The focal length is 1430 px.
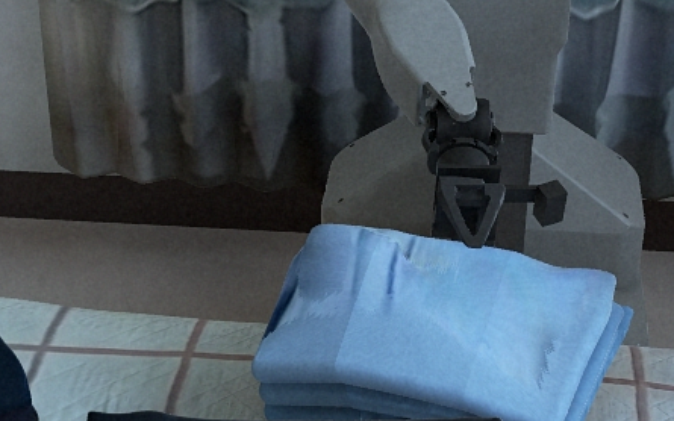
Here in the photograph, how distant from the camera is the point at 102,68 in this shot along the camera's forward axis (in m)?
2.534

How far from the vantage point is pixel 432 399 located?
1.291 m

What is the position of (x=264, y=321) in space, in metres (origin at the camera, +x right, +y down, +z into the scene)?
(-0.131, 0.200, 2.549)

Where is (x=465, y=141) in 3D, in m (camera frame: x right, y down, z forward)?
(0.137, -0.074, 1.549)

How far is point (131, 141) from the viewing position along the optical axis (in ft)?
8.454

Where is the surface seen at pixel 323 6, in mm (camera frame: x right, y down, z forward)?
(-24, -342, 2418)

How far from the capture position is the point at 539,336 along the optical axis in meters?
1.350

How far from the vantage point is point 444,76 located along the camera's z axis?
159.2 centimetres

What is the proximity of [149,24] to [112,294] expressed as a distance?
1.679 ft

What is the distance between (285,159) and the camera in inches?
101.80

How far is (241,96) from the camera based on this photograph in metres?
2.516

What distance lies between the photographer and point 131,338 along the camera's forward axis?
5.309 ft

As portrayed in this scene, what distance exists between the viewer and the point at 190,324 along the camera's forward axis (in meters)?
1.651
